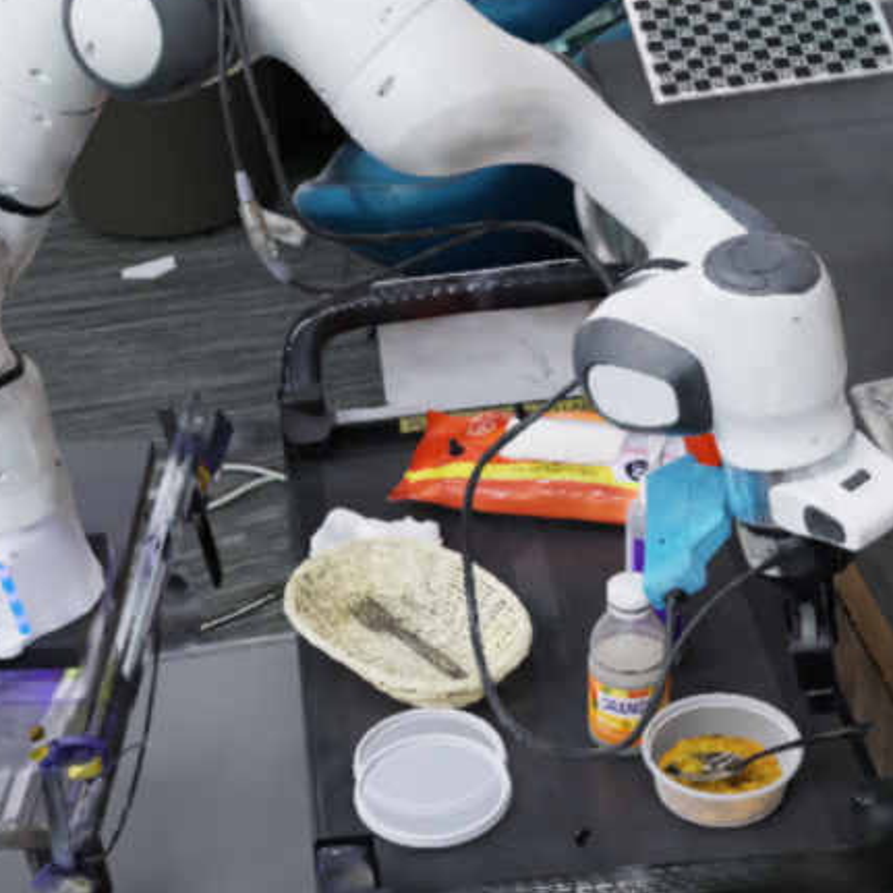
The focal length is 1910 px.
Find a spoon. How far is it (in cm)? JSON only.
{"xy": [730, 761], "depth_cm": 144.7}
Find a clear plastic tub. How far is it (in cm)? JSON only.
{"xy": [678, 726], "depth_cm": 147.2}
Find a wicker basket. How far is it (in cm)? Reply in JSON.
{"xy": [434, 690], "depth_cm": 148.5}
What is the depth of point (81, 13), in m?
1.205
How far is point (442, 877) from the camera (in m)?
1.405
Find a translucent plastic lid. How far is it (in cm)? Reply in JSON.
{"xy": [411, 798], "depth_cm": 145.6}
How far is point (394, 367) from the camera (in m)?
1.929
